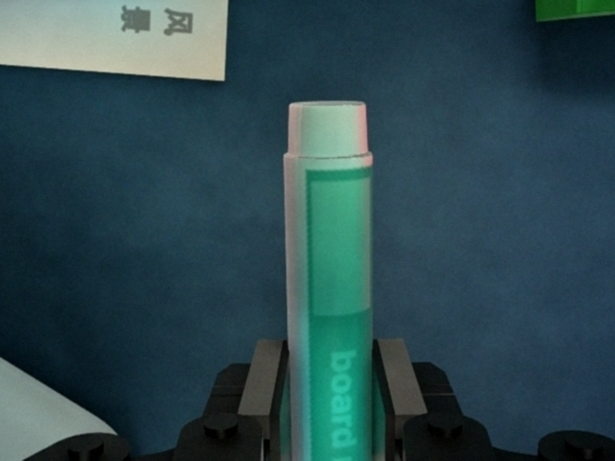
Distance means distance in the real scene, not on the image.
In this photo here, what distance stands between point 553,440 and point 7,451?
15.2 cm

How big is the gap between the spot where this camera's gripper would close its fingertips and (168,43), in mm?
126

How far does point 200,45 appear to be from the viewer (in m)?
0.230

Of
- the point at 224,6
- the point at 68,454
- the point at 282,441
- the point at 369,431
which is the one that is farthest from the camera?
the point at 224,6

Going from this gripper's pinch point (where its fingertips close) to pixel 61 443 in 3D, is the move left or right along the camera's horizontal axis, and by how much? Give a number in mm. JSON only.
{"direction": "left", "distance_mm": 40}

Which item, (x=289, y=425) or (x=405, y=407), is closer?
(x=405, y=407)

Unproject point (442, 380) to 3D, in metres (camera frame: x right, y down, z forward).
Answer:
(0.025, 0.027, 0.143)

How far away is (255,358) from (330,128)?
0.146ft

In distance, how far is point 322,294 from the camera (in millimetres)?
139

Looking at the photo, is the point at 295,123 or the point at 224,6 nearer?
the point at 295,123

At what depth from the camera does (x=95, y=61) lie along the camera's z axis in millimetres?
232

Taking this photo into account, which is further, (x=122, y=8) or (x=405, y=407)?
(x=122, y=8)

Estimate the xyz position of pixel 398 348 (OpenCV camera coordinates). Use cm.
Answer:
(1.7, 2.2, 14.8)

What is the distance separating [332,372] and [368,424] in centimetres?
1.5

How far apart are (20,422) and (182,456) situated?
13.3cm

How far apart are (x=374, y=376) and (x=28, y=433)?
0.402 ft

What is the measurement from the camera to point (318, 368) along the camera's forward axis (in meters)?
0.142

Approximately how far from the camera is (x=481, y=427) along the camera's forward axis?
0.373 feet

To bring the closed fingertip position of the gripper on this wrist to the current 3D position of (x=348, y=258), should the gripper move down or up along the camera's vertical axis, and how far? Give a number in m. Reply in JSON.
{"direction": "up", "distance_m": 0.028}

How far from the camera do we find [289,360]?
148 mm

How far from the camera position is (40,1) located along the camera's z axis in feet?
0.749

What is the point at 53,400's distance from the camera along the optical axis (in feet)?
0.792

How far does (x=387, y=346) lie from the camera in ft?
0.490

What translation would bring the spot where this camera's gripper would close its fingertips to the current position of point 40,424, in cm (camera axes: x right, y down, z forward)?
(-8.2, 2.3, 7.4)

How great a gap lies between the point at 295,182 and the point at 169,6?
0.373 feet

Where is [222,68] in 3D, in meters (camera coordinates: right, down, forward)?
(-0.025, -0.048, 0.232)

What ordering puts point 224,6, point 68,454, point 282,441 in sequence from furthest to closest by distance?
point 224,6 → point 282,441 → point 68,454
